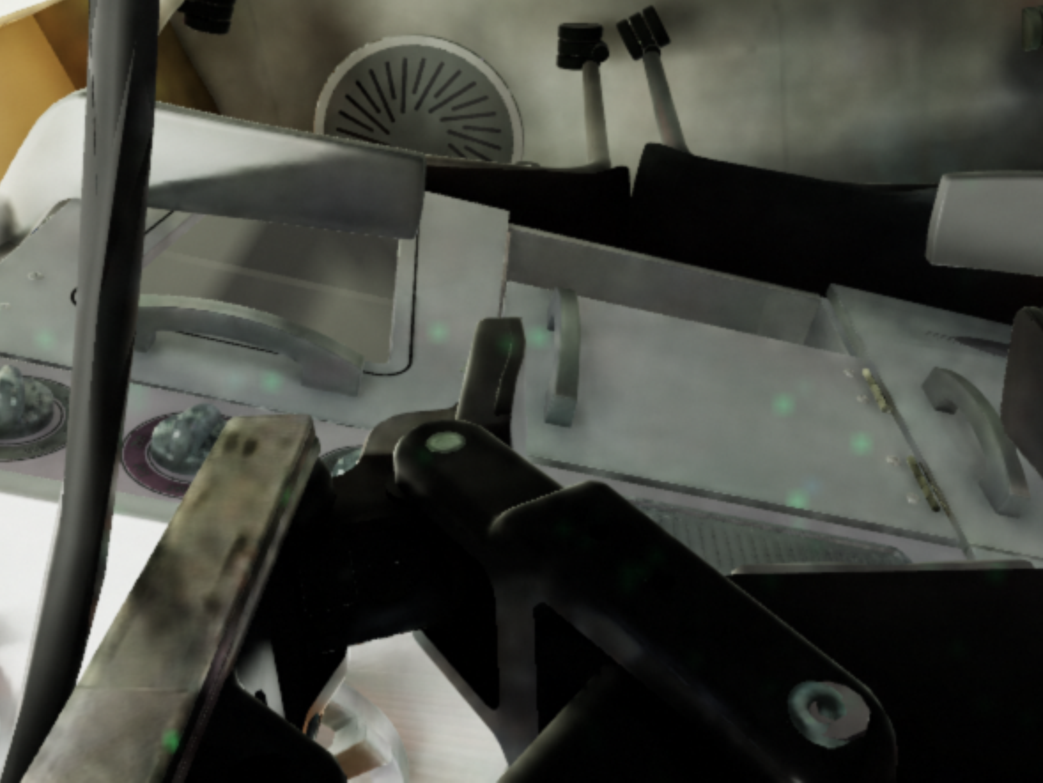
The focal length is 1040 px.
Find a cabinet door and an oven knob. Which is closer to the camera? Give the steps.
Cabinet door: pixel (767, 433), depth ≈ 56.1 cm
Oven knob: pixel (23, 404), depth ≈ 41.3 cm
Compare the depths: 41.3 < 56.1
Closer: oven knob
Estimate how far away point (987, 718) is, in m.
0.082
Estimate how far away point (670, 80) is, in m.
1.220
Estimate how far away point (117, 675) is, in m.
0.079
